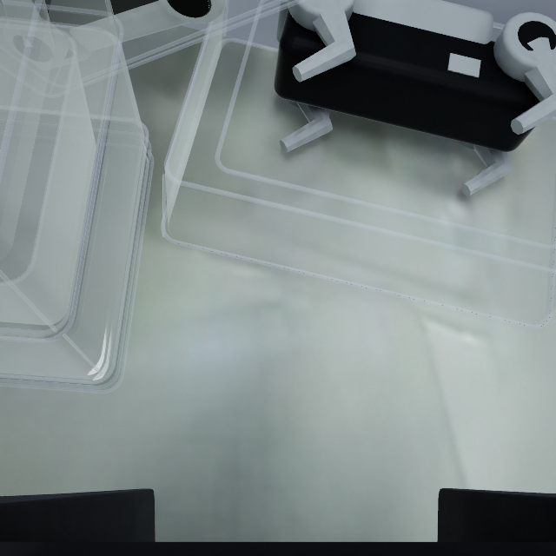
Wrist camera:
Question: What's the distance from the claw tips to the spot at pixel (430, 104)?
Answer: ~180 millimeters

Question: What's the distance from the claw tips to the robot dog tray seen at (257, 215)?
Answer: ~125 millimeters

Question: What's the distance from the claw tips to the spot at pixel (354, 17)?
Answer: ~190 millimeters

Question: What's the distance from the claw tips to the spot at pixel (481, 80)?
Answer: ~182 millimeters

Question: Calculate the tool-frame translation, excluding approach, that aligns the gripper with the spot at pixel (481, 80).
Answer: right: 73 millimeters and up: 112 millimeters

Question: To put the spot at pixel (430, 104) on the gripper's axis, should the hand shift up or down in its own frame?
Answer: up

